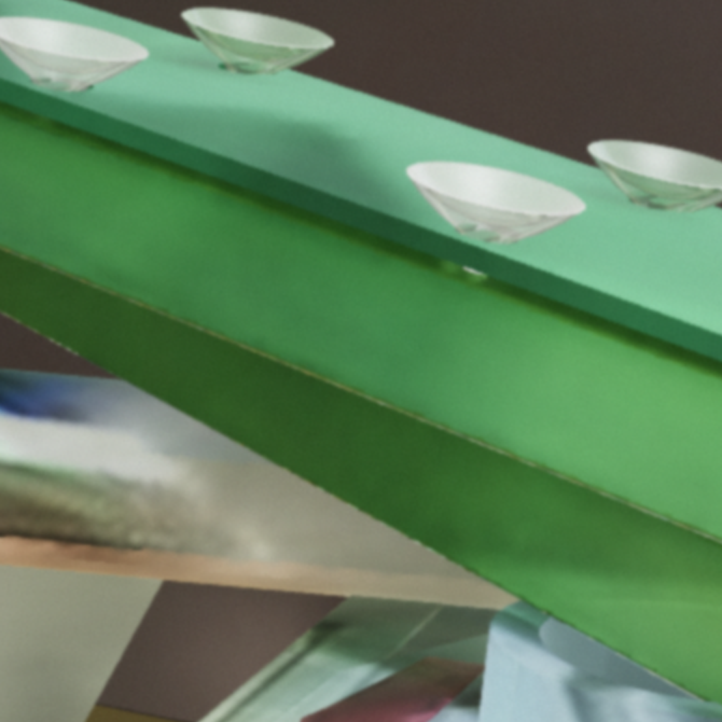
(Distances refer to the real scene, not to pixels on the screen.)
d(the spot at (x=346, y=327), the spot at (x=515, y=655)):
8.9cm
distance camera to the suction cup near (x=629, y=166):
85.0cm
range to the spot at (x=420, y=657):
89.0cm
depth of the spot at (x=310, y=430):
85.9cm
